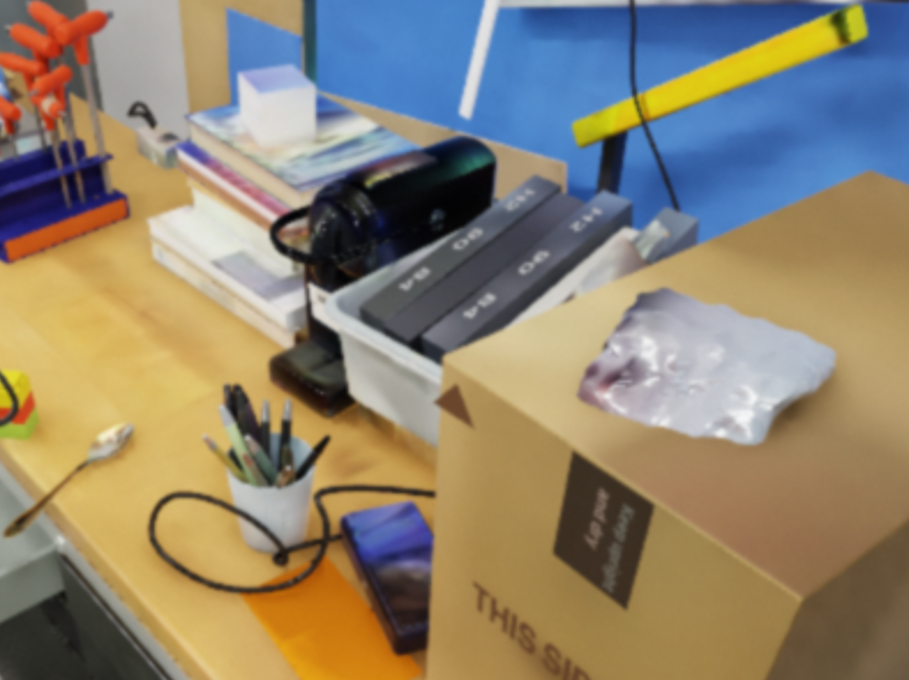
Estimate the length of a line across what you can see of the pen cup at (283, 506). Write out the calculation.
Actual size ~ 5.9 cm
Edges: (237, 509), (308, 505)
Size in the image = sqrt((308 - 237)**2 + (509 - 505)**2) = 71 px
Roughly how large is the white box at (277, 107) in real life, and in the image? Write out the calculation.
Actual size ~ 8.7 cm
Edges: (275, 67), (280, 145)
Size in the image = sqrt((280 - 275)**2 + (145 - 67)**2) = 78 px
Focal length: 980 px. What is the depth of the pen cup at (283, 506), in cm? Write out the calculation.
Distance from the camera = focal length * actual size / size in the image = 980 * 5.9 / 71 = 81.4 cm
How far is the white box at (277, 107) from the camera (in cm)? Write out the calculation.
Distance from the camera = focal length * actual size / size in the image = 980 * 8.7 / 78 = 109.3 cm
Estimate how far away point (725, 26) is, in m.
1.081
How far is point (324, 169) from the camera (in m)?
1.040
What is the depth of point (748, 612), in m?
0.431
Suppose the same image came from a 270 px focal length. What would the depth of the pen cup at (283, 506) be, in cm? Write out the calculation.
Distance from the camera = focal length * actual size / size in the image = 270 * 5.9 / 71 = 22.4 cm
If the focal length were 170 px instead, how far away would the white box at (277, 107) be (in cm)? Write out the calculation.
Distance from the camera = focal length * actual size / size in the image = 170 * 8.7 / 78 = 19.0 cm
